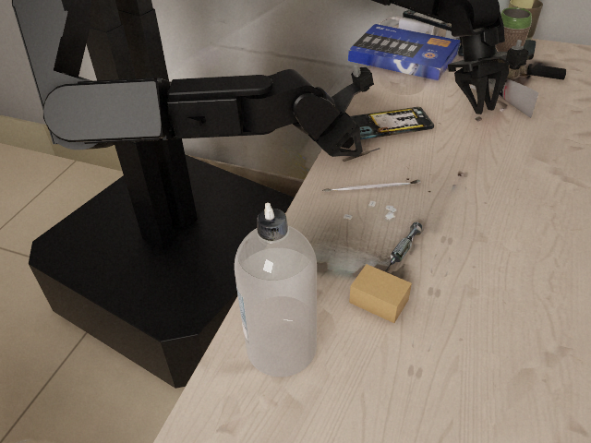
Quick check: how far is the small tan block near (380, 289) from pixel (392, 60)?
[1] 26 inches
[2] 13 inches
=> 1
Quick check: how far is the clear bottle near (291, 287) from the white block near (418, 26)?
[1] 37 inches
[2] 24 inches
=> 1
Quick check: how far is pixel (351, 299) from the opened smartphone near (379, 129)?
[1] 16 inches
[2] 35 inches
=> 1
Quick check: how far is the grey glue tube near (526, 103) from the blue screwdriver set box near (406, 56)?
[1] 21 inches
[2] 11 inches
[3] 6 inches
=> 2
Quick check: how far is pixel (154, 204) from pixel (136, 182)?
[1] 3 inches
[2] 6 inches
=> 1
